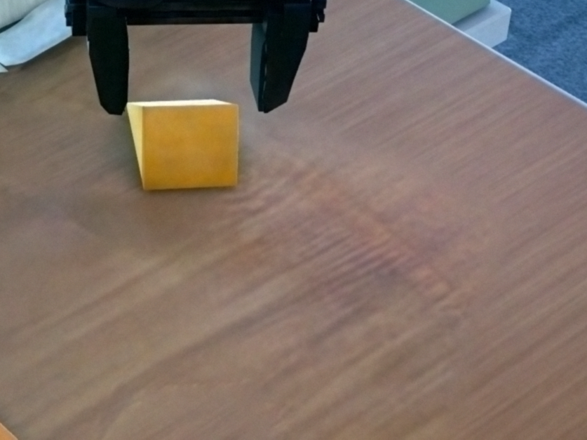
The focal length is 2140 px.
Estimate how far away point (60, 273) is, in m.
0.789
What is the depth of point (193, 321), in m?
0.772
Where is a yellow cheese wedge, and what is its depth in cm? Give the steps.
Location: (165, 156)
Edge pixels: (135, 146), (237, 142)
Span in the image = √((237 - 135)² + (146 - 142)²) = 102 px
Actual span ≈ 4.2 cm
Depth = focal length · actual span / span in the image = 2140 · 4.2 / 102 = 88.1 cm
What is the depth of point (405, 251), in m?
0.811
